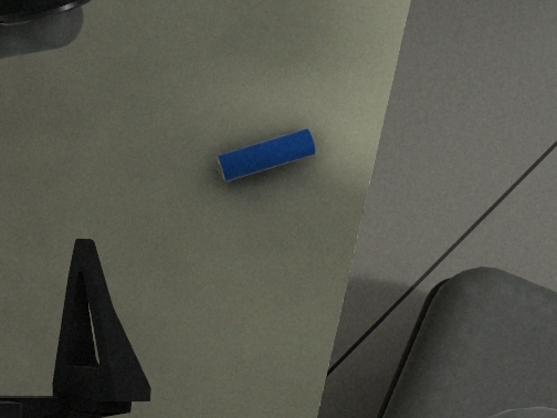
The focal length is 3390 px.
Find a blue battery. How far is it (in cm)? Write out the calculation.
Position in the image: (274, 147)
Edges: (217, 169), (313, 140)
Apparent span = √((313 − 217)² + (169 − 140)²) = 100 px
Real span ≈ 5.1 cm
Depth = focal length × real span / apparent span = 3390 × 5.1 / 100 = 172.9 cm
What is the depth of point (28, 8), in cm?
146.9
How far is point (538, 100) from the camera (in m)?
2.537
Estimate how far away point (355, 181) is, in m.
1.736
